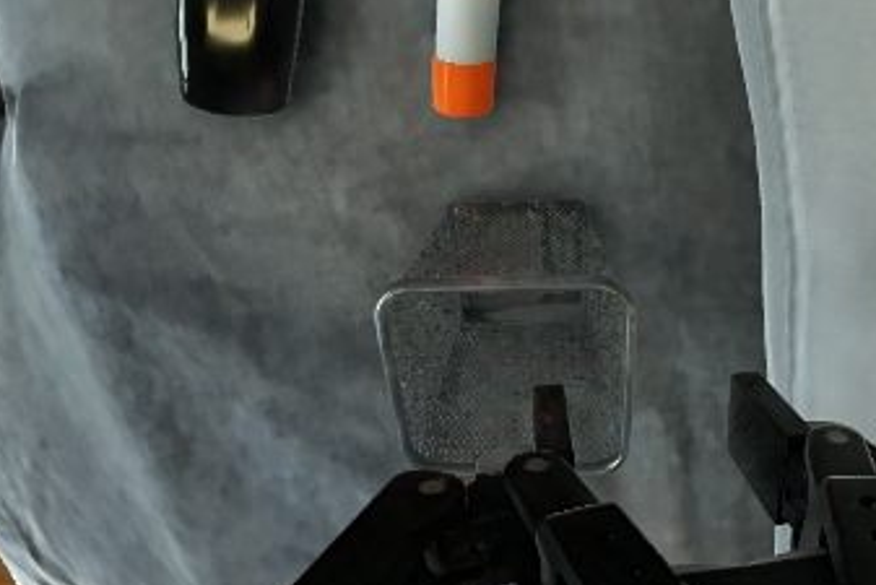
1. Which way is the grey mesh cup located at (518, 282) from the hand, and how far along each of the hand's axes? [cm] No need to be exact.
left by 3cm; up by 1cm; forward by 9cm
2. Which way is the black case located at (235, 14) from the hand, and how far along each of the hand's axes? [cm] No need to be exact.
left by 16cm; up by 12cm; forward by 15cm
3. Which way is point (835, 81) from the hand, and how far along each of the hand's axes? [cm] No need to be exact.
right by 5cm; up by 8cm; forward by 2cm
